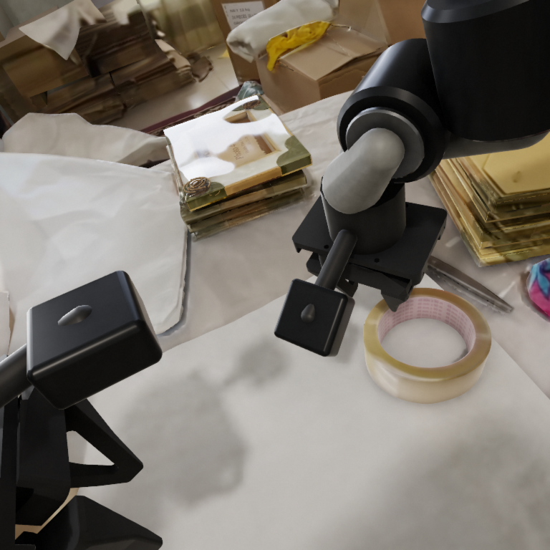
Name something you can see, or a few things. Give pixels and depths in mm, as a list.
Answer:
- scissors (450, 273): 463 mm
- packing tape roll (459, 372): 338 mm

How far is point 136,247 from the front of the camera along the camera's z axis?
1.879ft

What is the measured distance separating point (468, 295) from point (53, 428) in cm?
41.0

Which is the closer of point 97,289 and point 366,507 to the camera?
point 97,289

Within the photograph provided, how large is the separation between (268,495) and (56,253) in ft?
1.486

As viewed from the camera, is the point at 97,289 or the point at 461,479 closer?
the point at 97,289

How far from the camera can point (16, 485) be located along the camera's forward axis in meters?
0.147

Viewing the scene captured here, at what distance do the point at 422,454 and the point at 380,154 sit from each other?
275 mm

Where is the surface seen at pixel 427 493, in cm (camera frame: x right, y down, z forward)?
(12.5, 17.9, 32.8)

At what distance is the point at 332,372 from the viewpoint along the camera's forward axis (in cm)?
41.8

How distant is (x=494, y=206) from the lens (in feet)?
1.317

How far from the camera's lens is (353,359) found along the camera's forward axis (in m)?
0.421

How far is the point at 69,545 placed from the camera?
0.150 metres

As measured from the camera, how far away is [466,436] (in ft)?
1.135

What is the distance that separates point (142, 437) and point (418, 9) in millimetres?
864

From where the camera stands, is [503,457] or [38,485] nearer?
[38,485]

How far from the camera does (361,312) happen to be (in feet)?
1.478

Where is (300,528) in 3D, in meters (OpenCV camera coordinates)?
(0.021, 0.209, 0.331)
